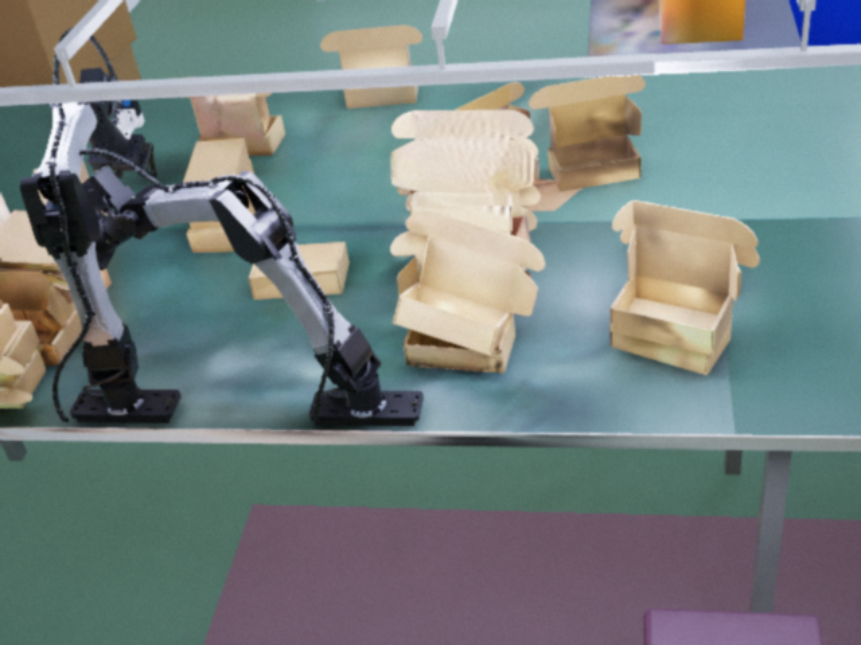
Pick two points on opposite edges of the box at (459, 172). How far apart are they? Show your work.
Actual size ≈ 27.0 cm
Edge pixels: (391, 172), (534, 172)
Apparent size = 534 − 391 = 143 px
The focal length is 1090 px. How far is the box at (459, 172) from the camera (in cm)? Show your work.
Depth = focal length × actual size / apparent size = 1090 × 27.0 / 143 = 205.8 cm
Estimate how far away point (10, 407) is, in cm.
207.7
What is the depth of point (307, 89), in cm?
168.9
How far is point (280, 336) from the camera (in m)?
2.156
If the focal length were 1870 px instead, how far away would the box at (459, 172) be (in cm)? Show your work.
Depth = focal length × actual size / apparent size = 1870 × 27.0 / 143 = 353.1 cm
